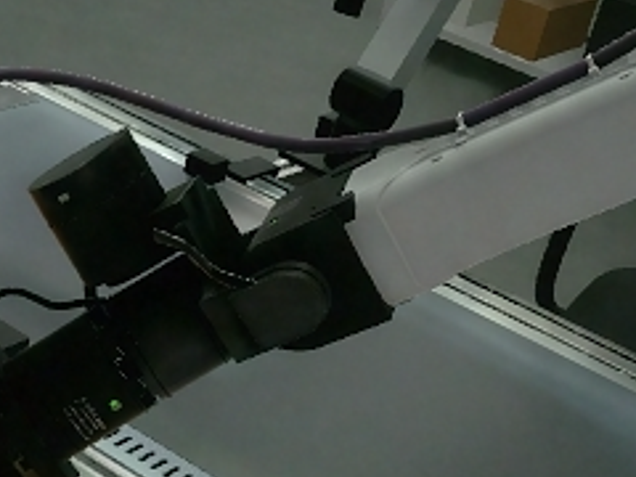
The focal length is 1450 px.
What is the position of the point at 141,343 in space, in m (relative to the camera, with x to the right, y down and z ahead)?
(-0.083, 0.049, 0.676)

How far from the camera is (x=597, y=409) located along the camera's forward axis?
1207 mm

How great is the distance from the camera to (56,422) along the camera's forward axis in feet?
2.209

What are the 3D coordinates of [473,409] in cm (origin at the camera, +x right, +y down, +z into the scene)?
(12.2, 13.6, 115.6)

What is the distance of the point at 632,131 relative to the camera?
60.6cm

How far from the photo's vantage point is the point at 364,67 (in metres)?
1.528

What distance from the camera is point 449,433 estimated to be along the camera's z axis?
111.4 centimetres

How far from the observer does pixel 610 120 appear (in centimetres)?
60.7

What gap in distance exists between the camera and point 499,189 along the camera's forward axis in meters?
0.627

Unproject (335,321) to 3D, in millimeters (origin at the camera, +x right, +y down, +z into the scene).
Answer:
(8, 38, 653)

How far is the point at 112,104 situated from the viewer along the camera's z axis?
157.1cm

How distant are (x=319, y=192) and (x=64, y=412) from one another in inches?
6.18

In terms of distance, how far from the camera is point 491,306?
4.414 feet
